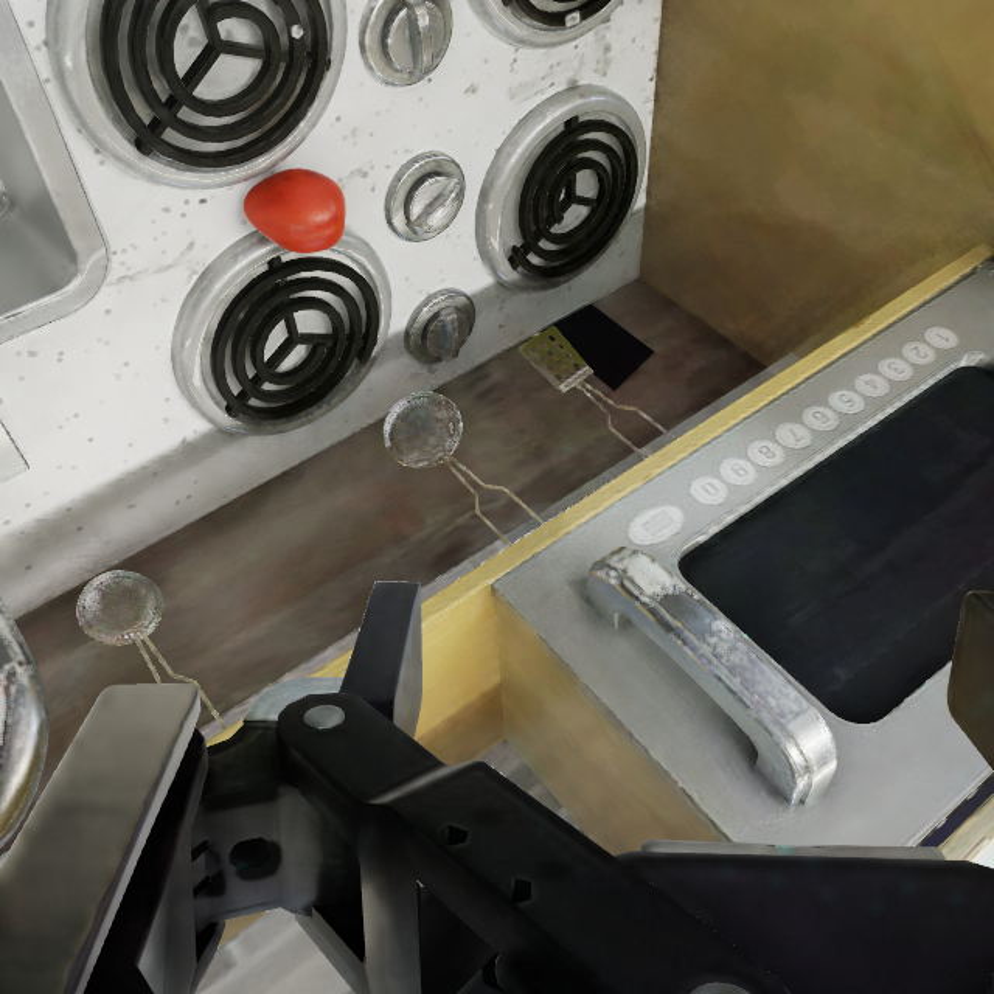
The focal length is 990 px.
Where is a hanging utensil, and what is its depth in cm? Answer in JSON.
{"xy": [434, 438], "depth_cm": 56.9}
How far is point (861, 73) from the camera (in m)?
0.504
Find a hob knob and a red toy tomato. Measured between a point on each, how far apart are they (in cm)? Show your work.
Hob knob: at (406, 44), depth ≈ 48.3 cm
Red toy tomato: at (292, 221), depth ≈ 48.0 cm
Gap in the image plane ≈ 10.3 cm
Depth gap = 48.3 − 48.0 = 0.3 cm
Distance = √(gap in the image plane² + depth gap²) = √(10.3² + 0.3²) = 10.3 cm
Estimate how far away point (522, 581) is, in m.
0.378
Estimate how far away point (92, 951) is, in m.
0.077
